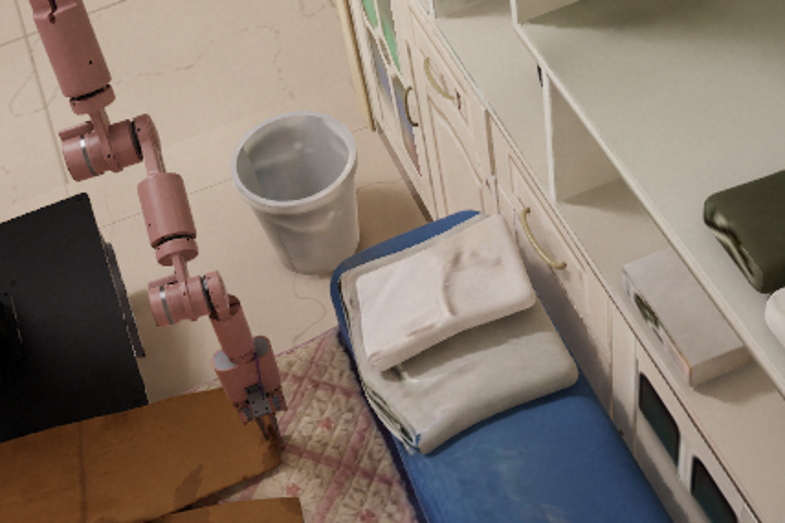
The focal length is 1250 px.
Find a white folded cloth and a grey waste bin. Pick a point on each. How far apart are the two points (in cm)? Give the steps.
White folded cloth: at (452, 281), depth ≈ 180.2 cm
Grey waste bin: at (296, 213), depth ≈ 254.7 cm
Offset in the image plane ≈ 24.5 cm
Depth offset = 254.7 − 180.2 = 74.5 cm
Total distance = √(offset in the image plane² + depth offset²) = √(24.5² + 74.5²) = 78.4 cm
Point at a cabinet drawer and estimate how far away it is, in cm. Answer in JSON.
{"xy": [540, 232], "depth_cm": 186.8}
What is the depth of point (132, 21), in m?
3.470
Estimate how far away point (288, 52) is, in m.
3.263
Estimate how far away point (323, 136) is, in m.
2.717
